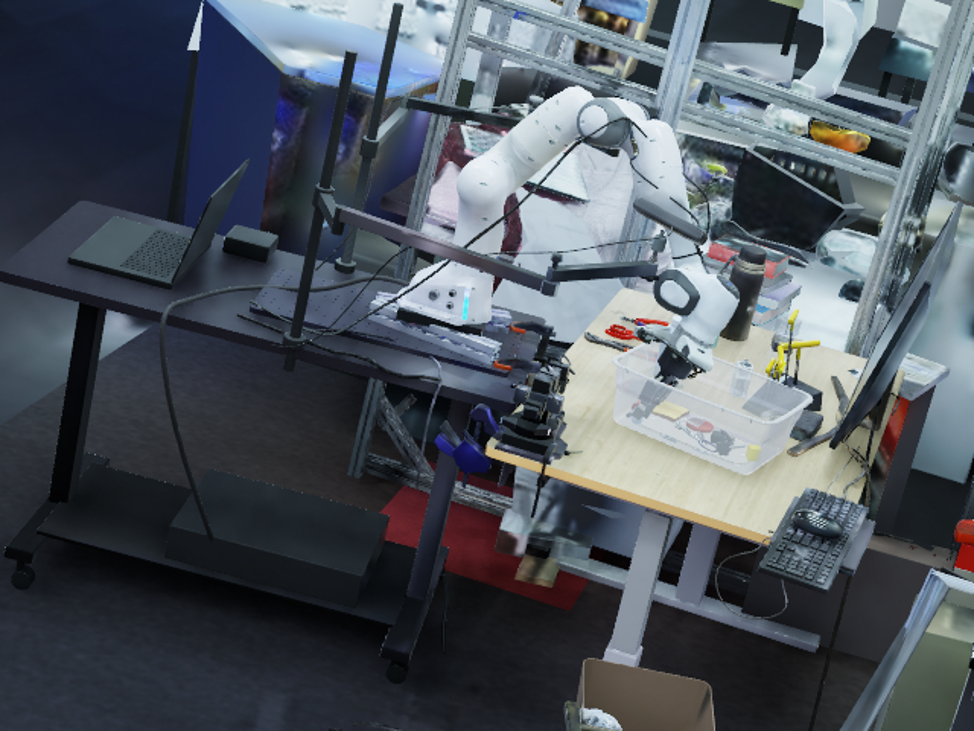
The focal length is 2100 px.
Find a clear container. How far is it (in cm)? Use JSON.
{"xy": [725, 422], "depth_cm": 443.4}
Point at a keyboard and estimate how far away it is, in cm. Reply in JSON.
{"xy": [807, 567], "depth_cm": 400.6}
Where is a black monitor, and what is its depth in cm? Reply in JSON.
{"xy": [906, 314], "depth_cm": 437.1}
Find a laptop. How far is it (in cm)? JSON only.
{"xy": [116, 242], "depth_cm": 495.4}
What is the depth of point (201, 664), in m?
4.843
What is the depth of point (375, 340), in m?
4.763
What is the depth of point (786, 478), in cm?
449.6
